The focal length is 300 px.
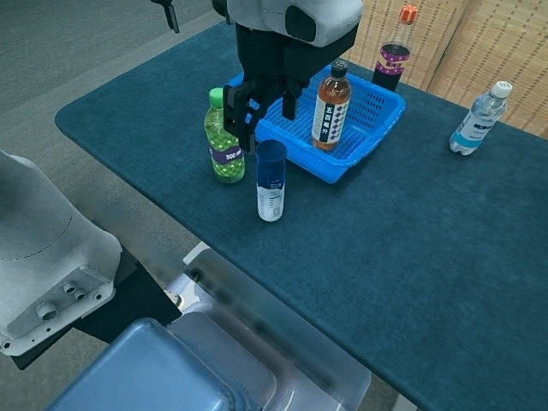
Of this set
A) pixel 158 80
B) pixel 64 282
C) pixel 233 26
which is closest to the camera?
pixel 64 282

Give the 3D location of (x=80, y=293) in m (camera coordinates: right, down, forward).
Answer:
(-0.298, 0.135, 0.464)

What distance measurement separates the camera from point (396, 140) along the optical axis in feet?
2.392

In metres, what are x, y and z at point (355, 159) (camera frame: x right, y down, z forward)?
(0.149, -0.084, 0.551)

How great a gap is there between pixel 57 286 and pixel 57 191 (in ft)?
0.460

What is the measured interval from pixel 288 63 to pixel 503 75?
4.207 ft

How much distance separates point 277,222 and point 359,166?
237mm

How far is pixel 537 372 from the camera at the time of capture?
0.447m

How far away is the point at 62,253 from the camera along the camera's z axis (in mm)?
420

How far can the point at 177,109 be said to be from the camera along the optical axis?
784 mm

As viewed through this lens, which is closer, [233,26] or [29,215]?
[29,215]

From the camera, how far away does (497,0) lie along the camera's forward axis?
1.048 metres

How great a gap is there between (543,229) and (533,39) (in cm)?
84.0

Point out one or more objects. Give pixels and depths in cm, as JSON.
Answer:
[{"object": "clear water bottle", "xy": [471, 133], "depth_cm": 65.3}, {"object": "cola bottle", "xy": [385, 67], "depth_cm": 67.2}, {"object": "brown tea bottle", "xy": [328, 106], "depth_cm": 59.3}]

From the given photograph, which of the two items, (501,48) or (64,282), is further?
(501,48)

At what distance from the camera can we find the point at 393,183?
0.652 metres

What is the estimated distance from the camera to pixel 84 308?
18.91 inches

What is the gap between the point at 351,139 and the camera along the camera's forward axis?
2.395 feet
